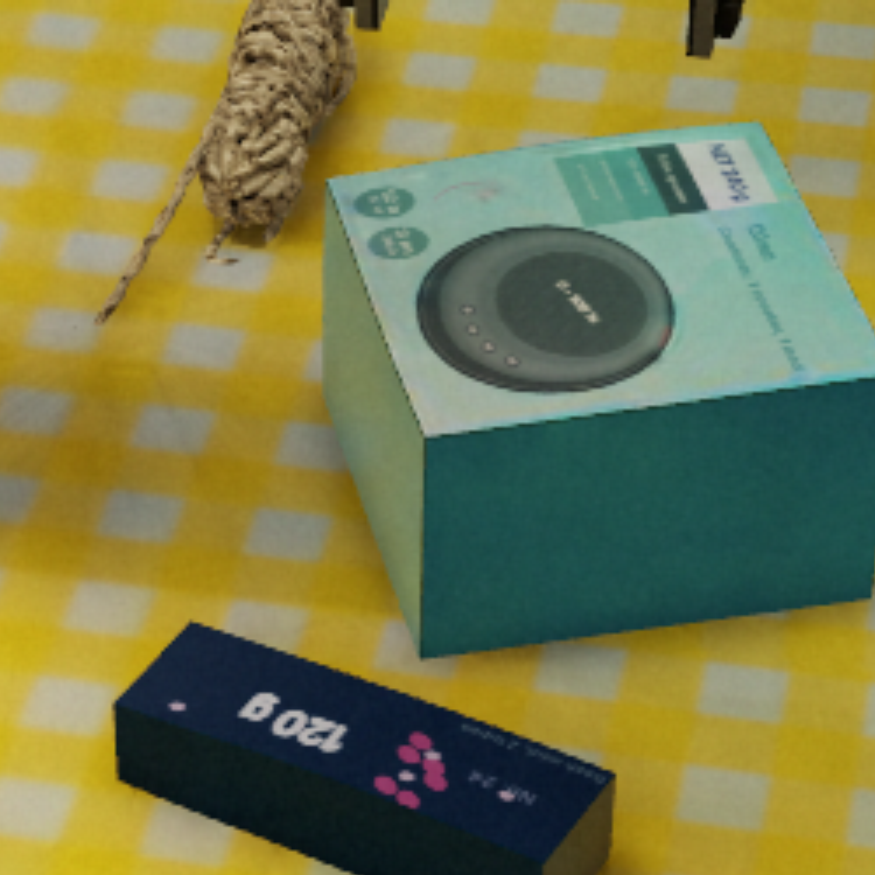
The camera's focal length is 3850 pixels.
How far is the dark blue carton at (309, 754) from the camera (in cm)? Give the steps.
True span ≈ 16.5 cm
Edges: (132, 682), (599, 871)
Span in the image = √((599 − 132)² + (871 − 682)²) = 504 px
Distance = focal length × true span / span in the image = 3850 × 16.5 / 504 = 126.0 cm
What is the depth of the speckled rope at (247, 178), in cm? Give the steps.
True span ≈ 4.5 cm
Edges: (193, 152), (293, 200)
Span in the image = √((293 − 193)² + (200 − 152)²) = 111 px
Distance = focal length × true span / span in the image = 3850 × 4.5 / 111 = 156.1 cm
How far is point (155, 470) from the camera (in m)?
1.412
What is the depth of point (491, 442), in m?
1.269
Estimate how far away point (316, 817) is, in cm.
123.8
